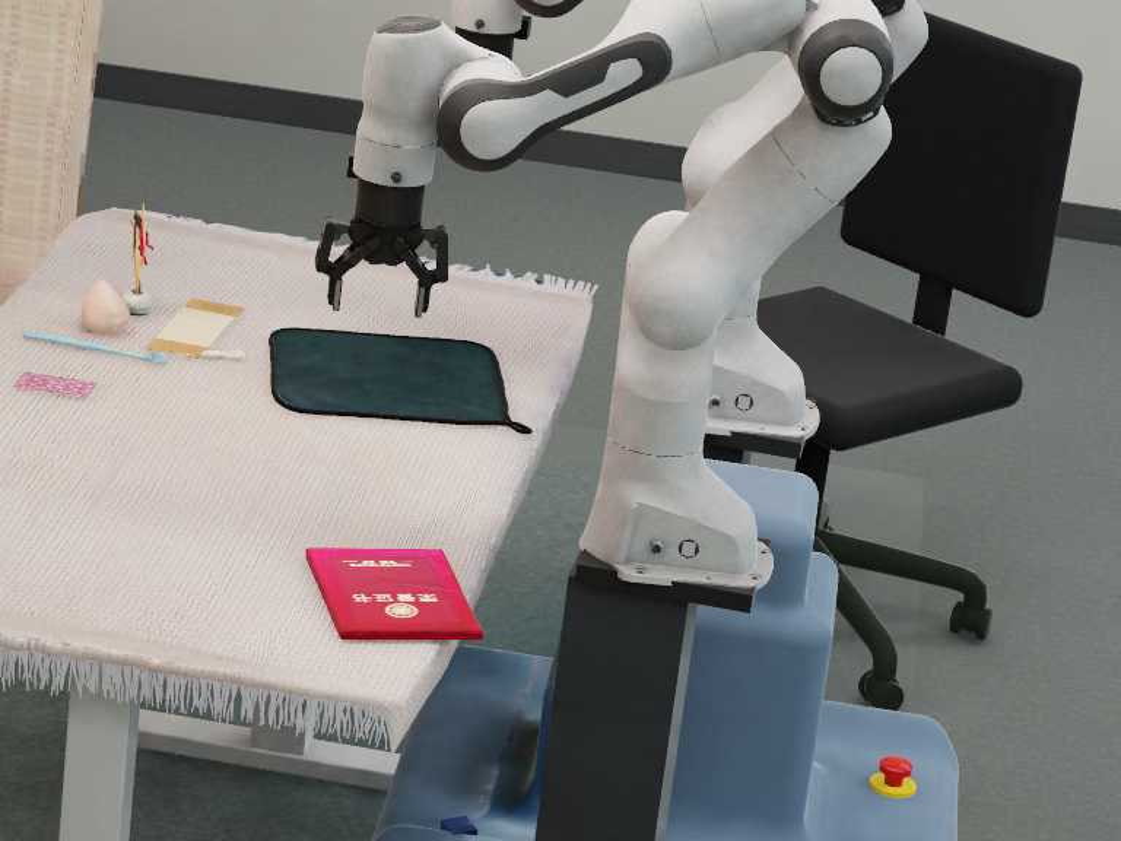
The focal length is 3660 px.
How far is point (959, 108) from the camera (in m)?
5.810
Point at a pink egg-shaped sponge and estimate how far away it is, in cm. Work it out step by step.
Location: (116, 319)
Opposite edges: (86, 295), (122, 331)
Size in the image = √((122 − 86)² + (331 − 295)²) = 51 px
Physical size ≈ 6.6 cm
Distance = focal length × physical size / size in the image = 3660 × 6.6 / 51 = 473.6 cm
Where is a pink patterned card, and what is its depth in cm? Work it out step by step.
Location: (34, 377)
Opposite edges: (19, 379), (93, 390)
Size in the image = √((93 − 19)² + (390 − 379)²) = 75 px
Physical size ≈ 9.3 cm
Distance = focal length × physical size / size in the image = 3660 × 9.3 / 75 = 453.8 cm
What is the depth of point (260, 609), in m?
3.993
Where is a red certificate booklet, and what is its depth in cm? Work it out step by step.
Location: (387, 600)
Opposite edges: (321, 593), (463, 593)
Size in the image = 463 − 321 = 142 px
Physical size ≈ 16.1 cm
Distance = focal length × physical size / size in the image = 3660 × 16.1 / 142 = 415.0 cm
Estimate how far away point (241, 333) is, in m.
4.787
